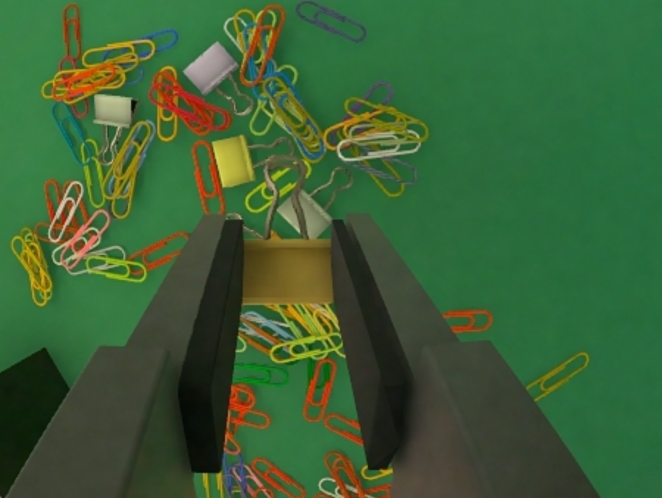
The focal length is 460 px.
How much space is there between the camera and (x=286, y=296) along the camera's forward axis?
0.078m

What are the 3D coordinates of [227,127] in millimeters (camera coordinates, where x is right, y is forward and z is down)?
(-37, 159, -44)

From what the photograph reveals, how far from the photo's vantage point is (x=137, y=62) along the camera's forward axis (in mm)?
152

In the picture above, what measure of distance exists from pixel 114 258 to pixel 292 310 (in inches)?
2.87

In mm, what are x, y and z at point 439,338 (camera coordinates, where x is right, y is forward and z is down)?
(11, 47, 9)

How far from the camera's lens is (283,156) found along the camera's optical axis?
0.083 metres

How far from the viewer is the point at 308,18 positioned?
0.152 meters

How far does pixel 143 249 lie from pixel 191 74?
0.226 feet

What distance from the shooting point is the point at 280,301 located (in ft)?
0.255

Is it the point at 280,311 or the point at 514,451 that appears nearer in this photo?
the point at 514,451

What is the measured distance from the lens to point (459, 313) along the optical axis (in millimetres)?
165

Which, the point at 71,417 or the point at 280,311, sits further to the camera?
the point at 280,311

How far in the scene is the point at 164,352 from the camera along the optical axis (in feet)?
0.115

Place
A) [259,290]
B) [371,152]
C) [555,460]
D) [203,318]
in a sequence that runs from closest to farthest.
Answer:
[555,460], [203,318], [259,290], [371,152]

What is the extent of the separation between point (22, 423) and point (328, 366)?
0.408ft

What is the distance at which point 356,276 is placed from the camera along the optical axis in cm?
6.0

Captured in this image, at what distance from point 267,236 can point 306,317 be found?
87mm
